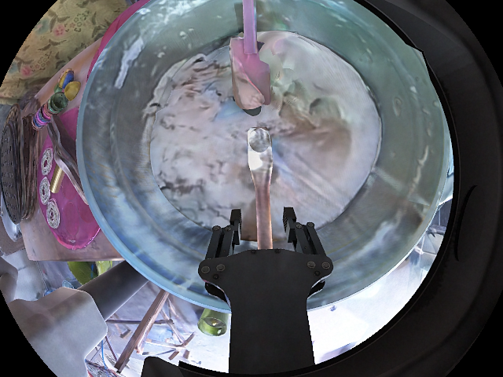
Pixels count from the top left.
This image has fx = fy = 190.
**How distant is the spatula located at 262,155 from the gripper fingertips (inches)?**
3.4 in

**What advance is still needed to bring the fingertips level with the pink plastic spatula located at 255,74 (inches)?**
5.9 in

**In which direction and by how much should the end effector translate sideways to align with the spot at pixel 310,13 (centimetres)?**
right: 8.1 cm

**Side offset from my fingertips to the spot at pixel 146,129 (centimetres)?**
left: 16.3 cm

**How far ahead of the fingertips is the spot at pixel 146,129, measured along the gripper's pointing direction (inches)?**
4.2 in

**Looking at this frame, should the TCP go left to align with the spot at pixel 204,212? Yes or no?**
yes

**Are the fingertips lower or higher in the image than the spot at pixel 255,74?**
lower

